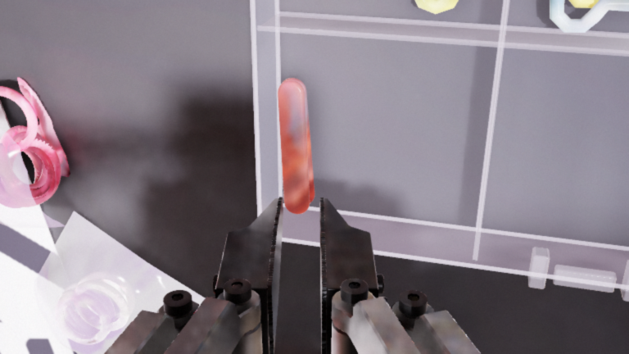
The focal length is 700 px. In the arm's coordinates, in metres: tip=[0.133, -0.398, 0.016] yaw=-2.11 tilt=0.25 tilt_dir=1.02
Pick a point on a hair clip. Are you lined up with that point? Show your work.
Hair clip: pixel (293, 142)
Where the gripper would land: (308, 191)
Gap right in the picture ≈ -0.005 m
Gap up in the picture ≈ 0.016 m
Picture right, in the arm's axes = (cos(yaw), sin(yaw)) = (cos(-2.11), sin(-2.11)) = (-0.513, -0.858)
Picture up, in the arm's axes = (-sin(yaw), cos(yaw)) = (0.858, -0.513)
Move = gap right × picture right + gap up × picture up = -0.005 × (-0.513, -0.858) + 0.016 × (0.858, -0.513) = (0.016, -0.004) m
Goal = tip + move = (0.133, -0.398) + (0.016, -0.004) = (0.149, -0.402) m
Length of the move = √(0.016² + (-0.004)²) = 0.016 m
Lined up (within 0.02 m)? 0.016 < 0.02, so yes
